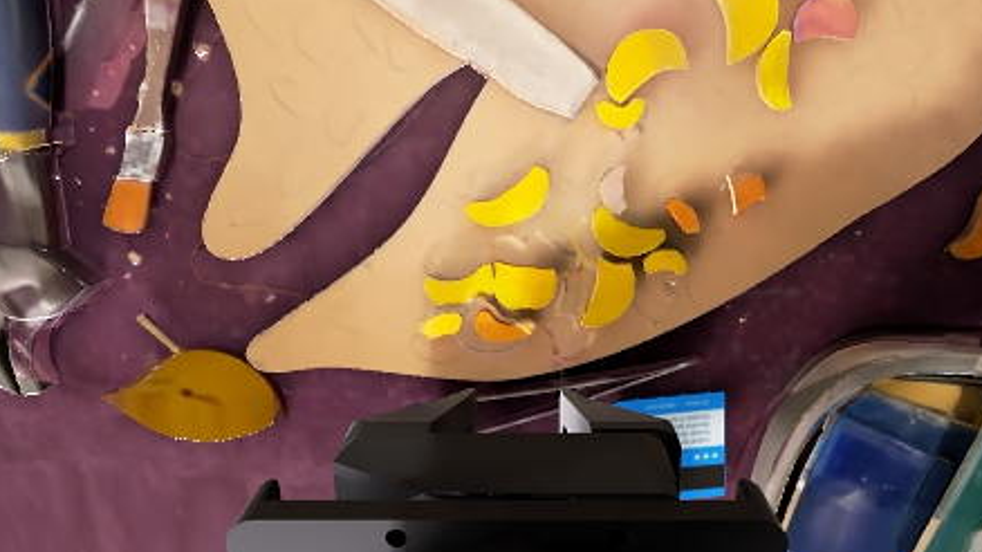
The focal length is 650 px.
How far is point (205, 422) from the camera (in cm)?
28.1
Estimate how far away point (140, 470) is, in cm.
29.5
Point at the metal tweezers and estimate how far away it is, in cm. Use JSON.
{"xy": [606, 382], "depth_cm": 27.0}
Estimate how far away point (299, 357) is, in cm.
26.8
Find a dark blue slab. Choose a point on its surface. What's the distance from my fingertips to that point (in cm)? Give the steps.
Where the fingertips would meet: at (518, 407), depth ≈ 22.1 cm
Dark blue slab: at (857, 465), depth ≈ 24.8 cm
Forward = object depth − fingertip depth = 24.8 − 22.1 = 2.7 cm
Right of the fingertips ≈ 13.0 cm
Down from the fingertips ≈ 2.6 cm
Straight-line distance = √(forward² + right² + down²) = √(2.7² + 13.0² + 2.6²) = 13.5 cm
